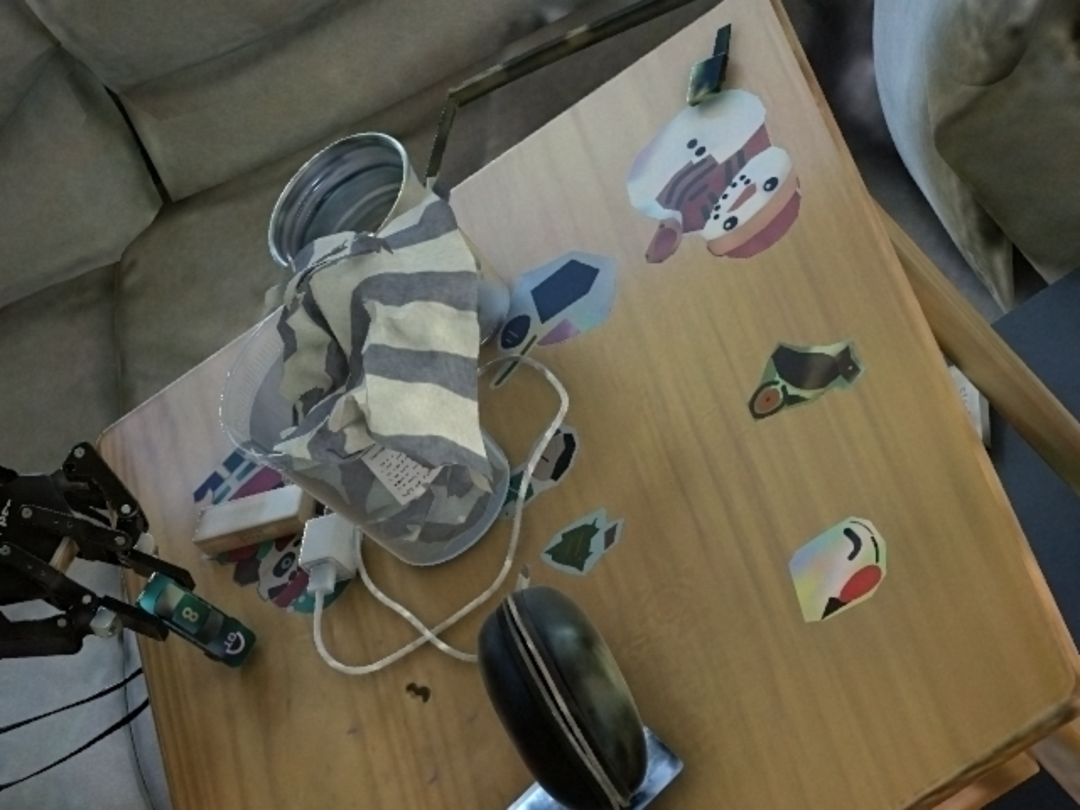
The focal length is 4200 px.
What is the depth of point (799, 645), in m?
2.132
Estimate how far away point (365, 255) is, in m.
2.265
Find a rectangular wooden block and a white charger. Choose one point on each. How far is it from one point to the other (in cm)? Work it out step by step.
Rectangular wooden block: pixel (287, 518), depth ≈ 239.7 cm
White charger: pixel (328, 566), depth ≈ 234.7 cm
Gap across the image ≈ 3.6 cm
Depth gap = 239.7 - 234.7 = 5.0 cm
Total distance = √(gap across the image² + depth gap²) = √(3.6² + 5.0²) = 6.2 cm
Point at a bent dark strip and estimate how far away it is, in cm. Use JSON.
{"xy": [706, 81], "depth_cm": 241.7}
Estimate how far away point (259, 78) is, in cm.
364.8
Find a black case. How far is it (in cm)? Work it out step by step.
Position in the image: (539, 684)
Edge pixels: (506, 732), (622, 674)
Span in the image = √((622 - 506)² + (732 - 674)²) = 130 px
True span ≈ 6.5 cm
Depth = focal length × true span / span in the image = 4200 × 6.5 / 130 = 210.0 cm
